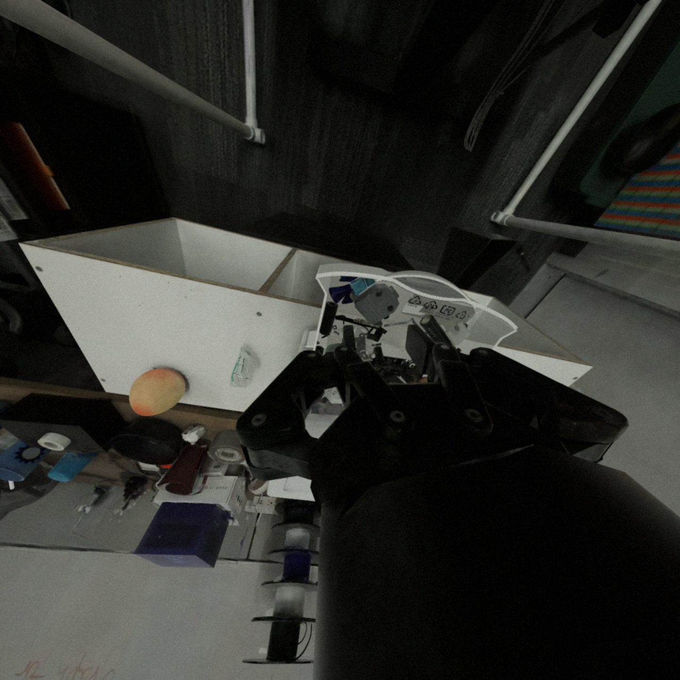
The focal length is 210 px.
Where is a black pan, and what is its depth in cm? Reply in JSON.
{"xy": [149, 440], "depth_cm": 67.9}
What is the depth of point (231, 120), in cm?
62.8
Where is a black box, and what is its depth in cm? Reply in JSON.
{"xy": [68, 420], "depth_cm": 51.6}
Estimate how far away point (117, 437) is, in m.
0.597
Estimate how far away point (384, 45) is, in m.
0.670
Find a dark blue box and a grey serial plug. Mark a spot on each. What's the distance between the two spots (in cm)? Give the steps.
Dark blue box: pixel (181, 545), depth: about 54.8 cm
Grey serial plug: pixel (372, 305), depth: about 19.1 cm
Offset across the image: about 71.1 cm
Depth offset = 54.8 - 19.1 = 35.7 cm
Total distance = sqrt(offset across the image^2 + depth offset^2) = sqrt(71.1^2 + 35.7^2) = 79.6 cm
